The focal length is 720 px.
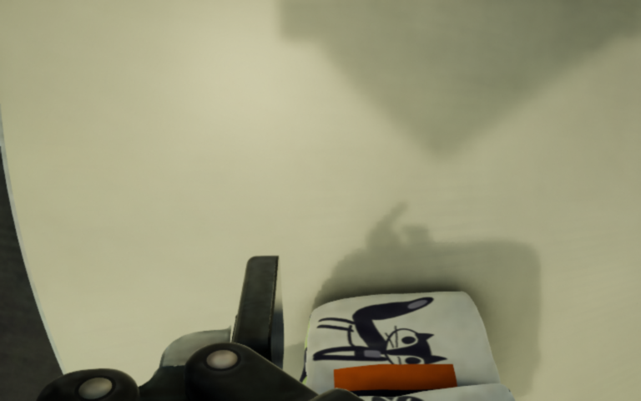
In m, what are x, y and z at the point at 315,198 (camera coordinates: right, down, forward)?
(-0.002, -0.001, 0.328)

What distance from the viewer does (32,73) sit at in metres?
0.31

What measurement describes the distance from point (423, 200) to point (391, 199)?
1.4cm

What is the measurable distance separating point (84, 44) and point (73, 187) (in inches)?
2.55

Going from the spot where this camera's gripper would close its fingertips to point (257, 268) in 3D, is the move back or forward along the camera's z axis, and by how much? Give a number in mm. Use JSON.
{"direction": "back", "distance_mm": 24}

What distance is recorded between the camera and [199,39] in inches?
11.90

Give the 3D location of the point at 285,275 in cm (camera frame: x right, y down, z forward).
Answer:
(-1.6, 3.5, 34.2)

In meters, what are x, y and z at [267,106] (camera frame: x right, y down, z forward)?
(-0.023, -0.041, 0.313)

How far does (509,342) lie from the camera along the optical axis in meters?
0.35

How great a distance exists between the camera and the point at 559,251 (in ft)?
1.11

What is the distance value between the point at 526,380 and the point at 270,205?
15.8 centimetres

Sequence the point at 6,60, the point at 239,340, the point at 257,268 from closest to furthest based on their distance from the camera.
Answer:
the point at 239,340 < the point at 257,268 < the point at 6,60

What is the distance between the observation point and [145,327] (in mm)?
352

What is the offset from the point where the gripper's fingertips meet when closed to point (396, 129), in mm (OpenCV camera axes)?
(-1, -46, 146)

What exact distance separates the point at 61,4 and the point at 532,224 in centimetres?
22.6

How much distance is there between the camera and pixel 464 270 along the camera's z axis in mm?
341

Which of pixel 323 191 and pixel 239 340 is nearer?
pixel 239 340

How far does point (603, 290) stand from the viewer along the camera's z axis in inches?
13.58

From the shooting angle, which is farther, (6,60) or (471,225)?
(471,225)

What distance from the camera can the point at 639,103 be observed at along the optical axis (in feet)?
1.02

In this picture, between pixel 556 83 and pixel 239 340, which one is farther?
pixel 556 83

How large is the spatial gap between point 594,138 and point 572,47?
42mm

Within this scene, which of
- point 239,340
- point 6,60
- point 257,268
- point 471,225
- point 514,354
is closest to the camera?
point 239,340

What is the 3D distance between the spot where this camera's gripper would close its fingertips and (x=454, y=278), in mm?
176

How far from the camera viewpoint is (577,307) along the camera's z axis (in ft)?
1.14

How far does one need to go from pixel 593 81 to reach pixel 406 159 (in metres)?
0.09

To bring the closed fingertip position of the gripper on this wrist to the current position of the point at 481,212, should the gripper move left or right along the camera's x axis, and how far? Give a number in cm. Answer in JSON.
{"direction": "right", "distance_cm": 4.0}
